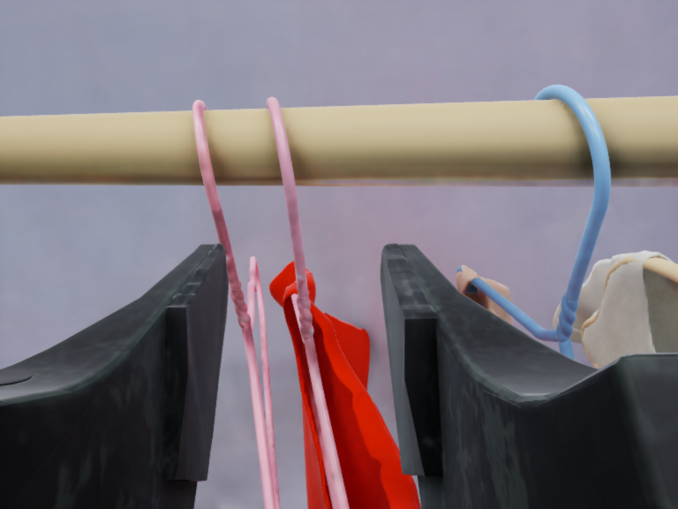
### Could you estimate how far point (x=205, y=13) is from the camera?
roughly 541 millimetres

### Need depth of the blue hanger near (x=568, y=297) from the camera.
roughly 254 millimetres

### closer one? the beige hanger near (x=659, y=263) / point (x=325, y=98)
the beige hanger near (x=659, y=263)

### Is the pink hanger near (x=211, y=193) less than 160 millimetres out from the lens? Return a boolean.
false

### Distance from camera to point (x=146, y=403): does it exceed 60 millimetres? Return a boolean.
true

